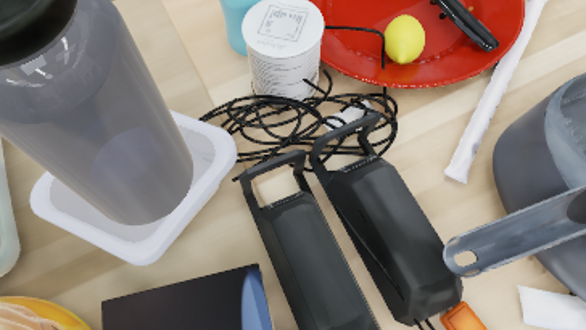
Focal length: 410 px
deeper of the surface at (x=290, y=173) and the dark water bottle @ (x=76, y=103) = The surface at (x=290, y=173)
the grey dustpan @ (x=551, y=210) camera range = 335 mm
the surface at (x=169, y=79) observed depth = 469 mm
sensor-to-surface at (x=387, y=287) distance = 351 mm
